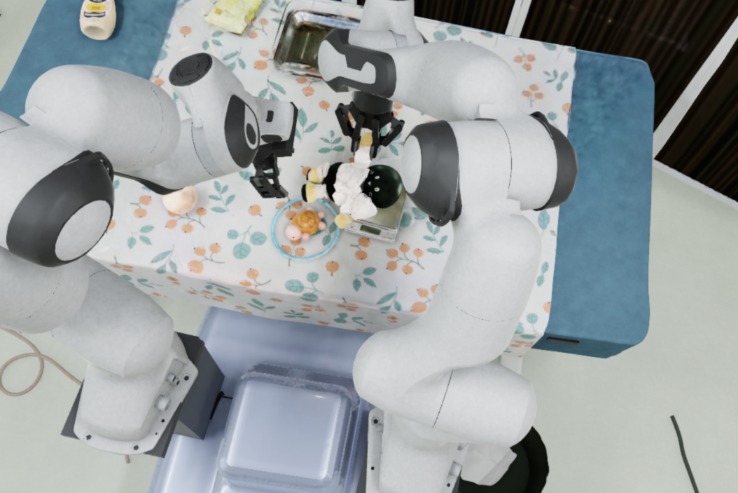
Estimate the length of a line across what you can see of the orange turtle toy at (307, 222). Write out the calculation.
Physical size ≈ 8.6 cm
Edges: (287, 236), (323, 212)
Apparent size = √((323 - 287)² + (236 - 212)²) = 43 px
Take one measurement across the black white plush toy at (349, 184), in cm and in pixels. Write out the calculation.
Physical size ≈ 12.6 cm
Edges: (335, 162), (371, 217)
Apparent size = √((371 - 335)² + (217 - 162)²) = 66 px
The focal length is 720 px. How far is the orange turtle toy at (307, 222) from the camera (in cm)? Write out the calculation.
Depth = focal length × physical size / apparent size = 720 × 8.6 / 43 = 144.0 cm
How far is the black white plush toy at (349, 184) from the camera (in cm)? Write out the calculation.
Depth = focal length × physical size / apparent size = 720 × 12.6 / 66 = 137.5 cm
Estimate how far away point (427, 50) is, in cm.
95.1
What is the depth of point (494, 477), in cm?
181.1
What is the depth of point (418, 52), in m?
0.961
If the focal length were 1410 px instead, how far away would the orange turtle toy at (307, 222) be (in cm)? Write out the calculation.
Depth = focal length × physical size / apparent size = 1410 × 8.6 / 43 = 282.0 cm
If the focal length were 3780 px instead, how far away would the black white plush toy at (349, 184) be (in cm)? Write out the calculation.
Depth = focal length × physical size / apparent size = 3780 × 12.6 / 66 = 721.6 cm
